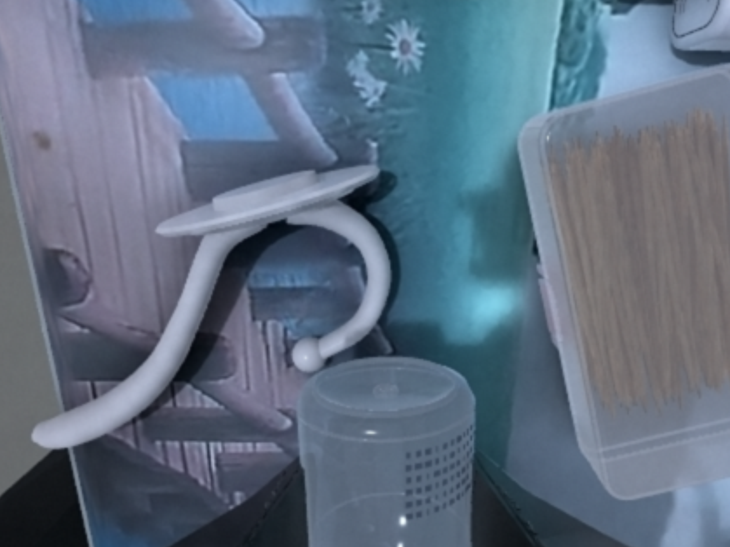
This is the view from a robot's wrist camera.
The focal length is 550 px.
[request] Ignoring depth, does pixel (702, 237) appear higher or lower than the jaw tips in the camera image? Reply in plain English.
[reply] Pixel (702, 237) is higher in the camera image.
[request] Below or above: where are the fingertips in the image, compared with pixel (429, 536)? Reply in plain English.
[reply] The fingertips appear above pixel (429, 536) in the image.
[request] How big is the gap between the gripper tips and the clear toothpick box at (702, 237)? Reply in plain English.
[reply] The clear toothpick box lies roughly 88 mm from the fingertips.
